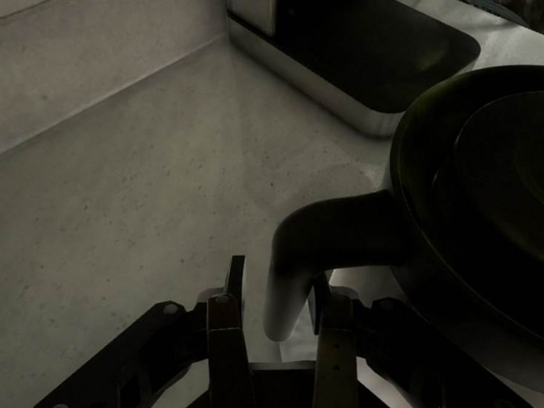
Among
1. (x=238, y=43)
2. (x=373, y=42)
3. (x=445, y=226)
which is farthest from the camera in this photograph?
(x=238, y=43)

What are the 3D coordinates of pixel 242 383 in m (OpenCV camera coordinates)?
(-0.008, 0.050, 0.102)

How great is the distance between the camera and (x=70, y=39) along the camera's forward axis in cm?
35.3

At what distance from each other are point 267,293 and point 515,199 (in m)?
0.11

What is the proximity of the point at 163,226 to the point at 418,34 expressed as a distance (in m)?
0.35

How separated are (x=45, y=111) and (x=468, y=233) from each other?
15.84 inches

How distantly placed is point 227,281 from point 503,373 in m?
0.11

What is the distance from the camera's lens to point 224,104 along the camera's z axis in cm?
41.0

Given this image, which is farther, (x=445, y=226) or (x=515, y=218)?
(x=445, y=226)

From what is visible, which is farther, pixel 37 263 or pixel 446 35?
pixel 446 35

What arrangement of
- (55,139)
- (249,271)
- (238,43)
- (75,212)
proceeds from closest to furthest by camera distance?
(249,271) < (75,212) < (55,139) < (238,43)

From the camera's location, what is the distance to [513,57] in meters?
0.46

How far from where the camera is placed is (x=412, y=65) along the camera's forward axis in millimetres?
384

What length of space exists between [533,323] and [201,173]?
0.945ft

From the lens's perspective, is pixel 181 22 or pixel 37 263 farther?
pixel 181 22

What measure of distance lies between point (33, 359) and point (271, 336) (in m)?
0.18

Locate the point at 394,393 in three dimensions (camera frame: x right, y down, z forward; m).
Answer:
(0.061, 0.094, 0.183)

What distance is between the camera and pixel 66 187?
34.7 cm

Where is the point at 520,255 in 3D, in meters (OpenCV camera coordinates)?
(0.075, 0.016, 0.111)

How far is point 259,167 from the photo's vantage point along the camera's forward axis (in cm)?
35.9

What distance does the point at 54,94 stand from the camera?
37.4cm

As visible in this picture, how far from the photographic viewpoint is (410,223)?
120 millimetres

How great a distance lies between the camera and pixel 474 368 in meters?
0.11
